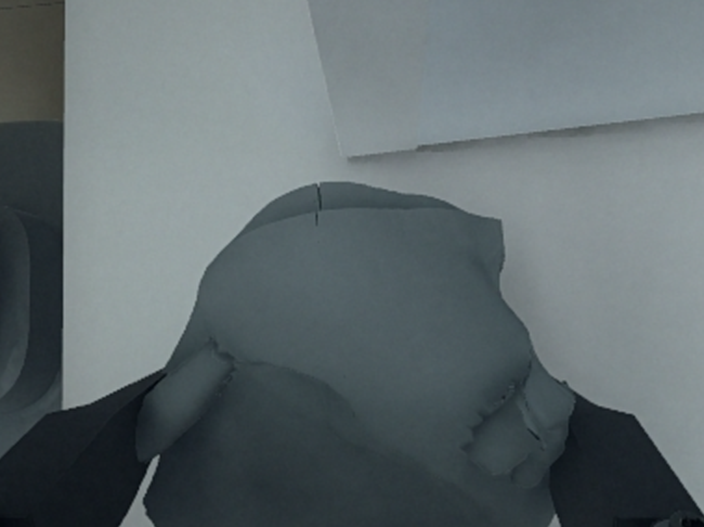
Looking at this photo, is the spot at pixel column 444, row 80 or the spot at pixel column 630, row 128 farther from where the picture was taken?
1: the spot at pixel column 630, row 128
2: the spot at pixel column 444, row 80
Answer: 1
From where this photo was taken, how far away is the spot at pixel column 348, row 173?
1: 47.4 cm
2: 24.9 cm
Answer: 2
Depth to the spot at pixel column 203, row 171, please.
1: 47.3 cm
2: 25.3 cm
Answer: 2
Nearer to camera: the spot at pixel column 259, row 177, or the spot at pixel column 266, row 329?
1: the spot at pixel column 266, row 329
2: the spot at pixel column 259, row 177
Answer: 1
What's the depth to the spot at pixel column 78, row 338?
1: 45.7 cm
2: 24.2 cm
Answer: 2
